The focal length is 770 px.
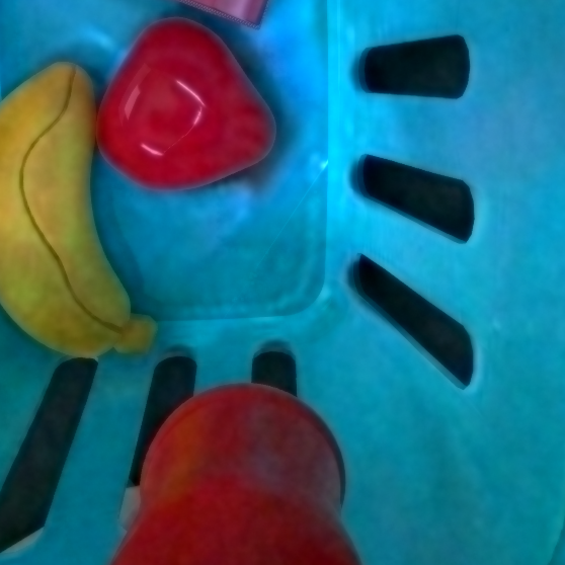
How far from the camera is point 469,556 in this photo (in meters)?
0.156

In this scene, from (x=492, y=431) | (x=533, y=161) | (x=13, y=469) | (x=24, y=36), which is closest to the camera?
(x=533, y=161)

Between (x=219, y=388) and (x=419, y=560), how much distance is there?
0.075 meters

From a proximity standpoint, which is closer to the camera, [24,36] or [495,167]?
[495,167]

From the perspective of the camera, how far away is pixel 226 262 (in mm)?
251

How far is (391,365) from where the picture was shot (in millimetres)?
212

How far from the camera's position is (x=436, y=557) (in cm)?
16.1

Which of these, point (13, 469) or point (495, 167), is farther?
point (13, 469)

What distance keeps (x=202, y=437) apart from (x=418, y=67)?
172 mm

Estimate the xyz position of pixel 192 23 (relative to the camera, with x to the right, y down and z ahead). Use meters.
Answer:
(-0.027, -0.077, 0.221)

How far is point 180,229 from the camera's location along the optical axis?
24.7 centimetres

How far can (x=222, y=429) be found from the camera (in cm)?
10.2

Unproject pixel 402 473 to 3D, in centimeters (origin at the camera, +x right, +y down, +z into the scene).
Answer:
(2.8, 4.5, 18.5)

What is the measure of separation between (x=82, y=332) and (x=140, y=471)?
0.070 metres

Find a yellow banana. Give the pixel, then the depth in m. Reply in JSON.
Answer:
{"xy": [37, 167], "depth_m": 0.210}

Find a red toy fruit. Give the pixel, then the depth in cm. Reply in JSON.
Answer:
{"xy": [202, 133], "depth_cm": 21.8}

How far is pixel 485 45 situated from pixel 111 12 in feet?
0.410

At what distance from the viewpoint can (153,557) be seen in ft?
0.247

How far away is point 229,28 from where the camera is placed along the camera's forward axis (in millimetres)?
231
